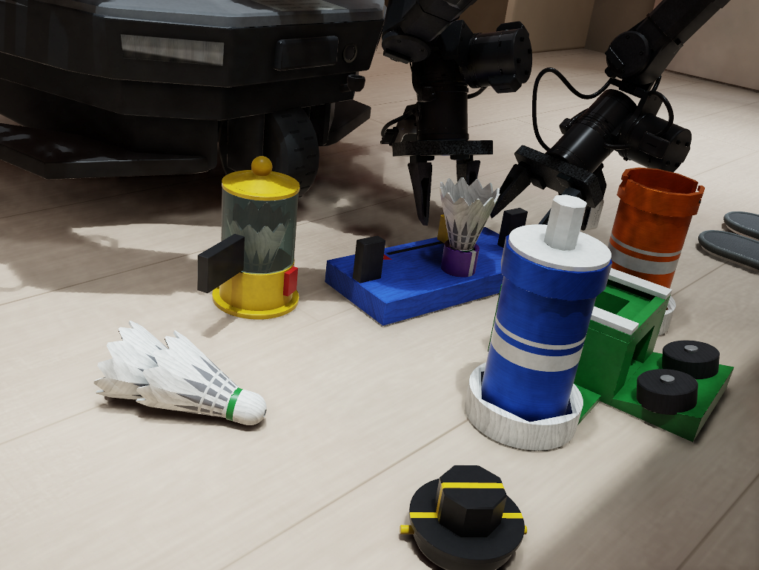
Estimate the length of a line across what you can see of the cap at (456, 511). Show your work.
True size ≈ 7.8 cm
Opposite edges: (425, 483), (509, 558)
Apparent size = √((509 - 425)² + (558 - 483)²) = 113 px
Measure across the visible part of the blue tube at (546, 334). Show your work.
True size ≈ 7.1 cm
Opposite edges: (494, 323), (584, 343)
Apparent size = √((584 - 494)² + (343 - 323)²) = 92 px
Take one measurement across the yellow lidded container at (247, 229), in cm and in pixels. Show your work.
True size ≈ 14.4 cm
Opposite edges: (247, 319), (248, 170)
Apparent size = √((248 - 247)² + (319 - 170)²) = 149 px
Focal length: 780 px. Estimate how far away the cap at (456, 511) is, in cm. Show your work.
Distance = focal length × true size / apparent size = 780 × 7.8 / 113 = 53.8 cm
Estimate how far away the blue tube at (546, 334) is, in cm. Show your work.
Distance = focal length × true size / apparent size = 780 × 7.1 / 92 = 60.2 cm
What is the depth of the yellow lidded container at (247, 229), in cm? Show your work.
Distance = focal length × true size / apparent size = 780 × 14.4 / 149 = 75.4 cm
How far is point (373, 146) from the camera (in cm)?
133.0
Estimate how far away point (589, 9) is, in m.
2.51
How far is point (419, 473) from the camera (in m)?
0.59
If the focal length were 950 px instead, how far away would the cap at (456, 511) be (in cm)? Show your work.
Distance = focal length × true size / apparent size = 950 × 7.8 / 113 = 65.6 cm
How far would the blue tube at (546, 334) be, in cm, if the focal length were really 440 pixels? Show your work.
Distance = focal length × true size / apparent size = 440 × 7.1 / 92 = 34.0 cm
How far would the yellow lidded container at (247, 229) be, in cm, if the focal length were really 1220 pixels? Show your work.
Distance = focal length × true size / apparent size = 1220 × 14.4 / 149 = 117.9 cm
